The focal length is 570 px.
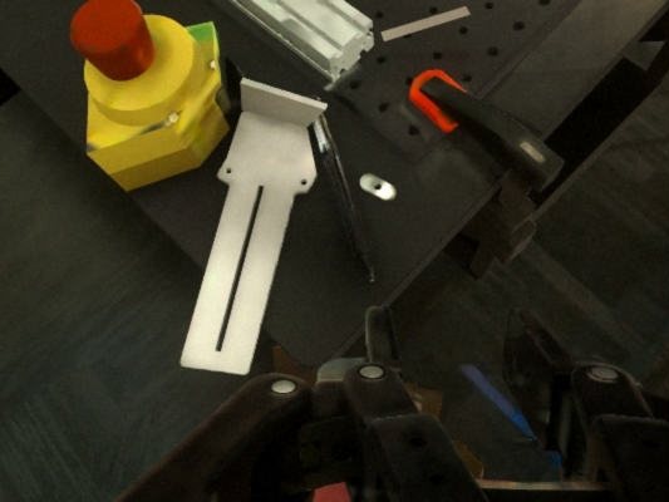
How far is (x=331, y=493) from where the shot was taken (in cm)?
95.7

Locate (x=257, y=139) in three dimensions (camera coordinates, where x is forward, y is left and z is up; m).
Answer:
(0.372, 0.050, 0.072)

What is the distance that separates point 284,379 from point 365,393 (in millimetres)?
17

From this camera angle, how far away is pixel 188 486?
0.086m

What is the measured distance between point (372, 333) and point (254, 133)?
10.13 inches

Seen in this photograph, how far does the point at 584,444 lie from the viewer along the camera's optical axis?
11.9 centimetres

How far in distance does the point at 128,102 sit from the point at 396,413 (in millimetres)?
272

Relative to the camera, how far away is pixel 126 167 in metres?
0.350

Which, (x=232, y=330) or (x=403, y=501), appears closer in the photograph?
(x=403, y=501)

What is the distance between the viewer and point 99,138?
328mm

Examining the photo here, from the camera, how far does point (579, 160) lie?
0.494 metres

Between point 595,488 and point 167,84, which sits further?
point 167,84

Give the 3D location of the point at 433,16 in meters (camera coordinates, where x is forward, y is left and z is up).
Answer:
(0.379, -0.065, 0.154)

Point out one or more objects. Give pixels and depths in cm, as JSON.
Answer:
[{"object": "white bracket", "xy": [270, 138], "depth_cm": 37.1}, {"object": "pen", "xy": [342, 196], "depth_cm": 34.6}, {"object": "small white oblong plate", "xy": [385, 192], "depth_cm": 35.2}, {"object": "emergency stop box", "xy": [157, 68], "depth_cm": 32.0}]

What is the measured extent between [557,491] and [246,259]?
273 mm

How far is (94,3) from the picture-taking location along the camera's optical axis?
0.305m

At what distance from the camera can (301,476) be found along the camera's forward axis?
0.114 meters
